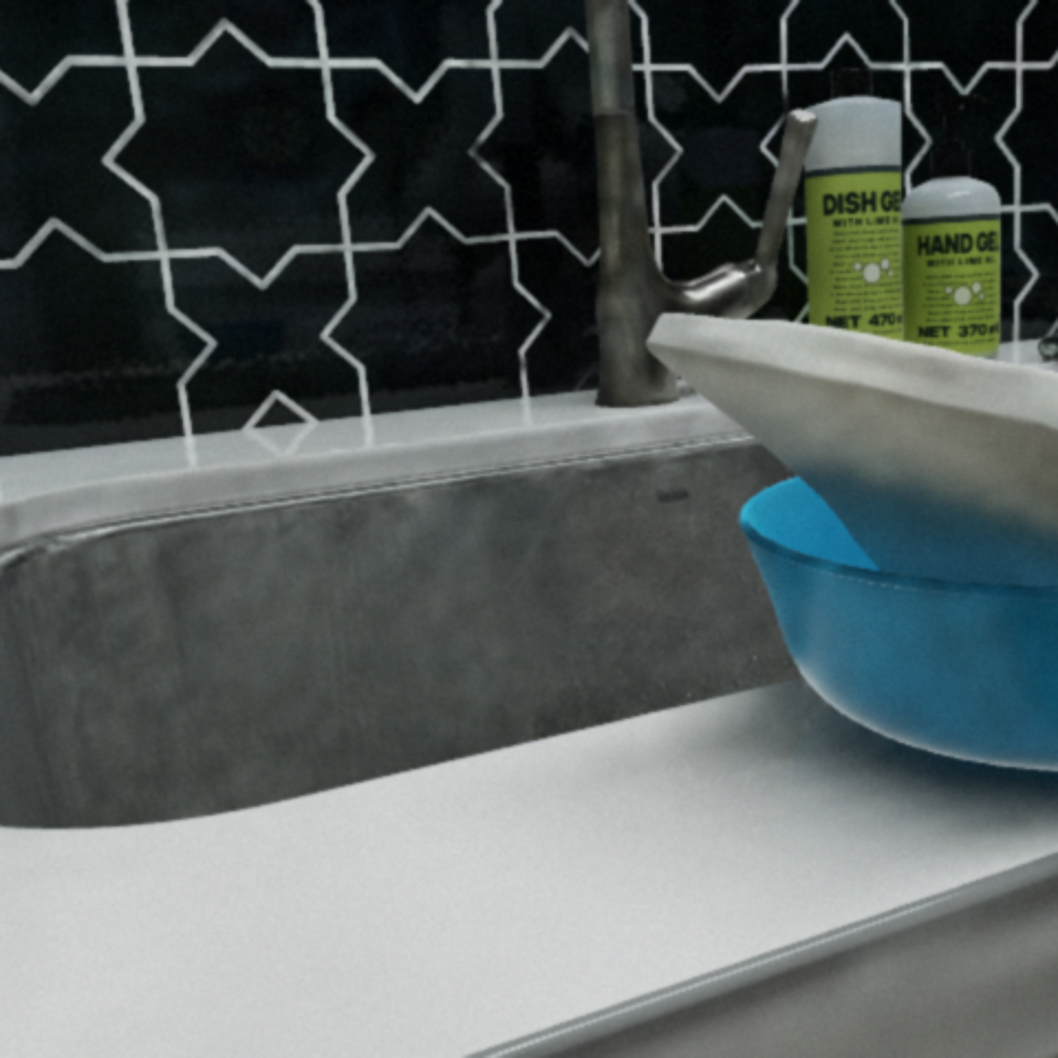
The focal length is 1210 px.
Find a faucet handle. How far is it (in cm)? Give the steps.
Location: (765, 274)
Endpoints: (751, 286), (796, 110)
Apparent size = sqrt((796 - 751)**2 + (286 - 110)**2) = 182 px
True size ~ 10.7 cm
Depth = focal length * true size / apparent size = 1210 * 10.7 / 182 = 71.1 cm
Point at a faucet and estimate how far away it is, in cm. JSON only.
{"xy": [638, 278], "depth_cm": 72.3}
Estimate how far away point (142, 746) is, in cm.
60.0
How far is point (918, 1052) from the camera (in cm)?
17.8
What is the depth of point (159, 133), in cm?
69.1
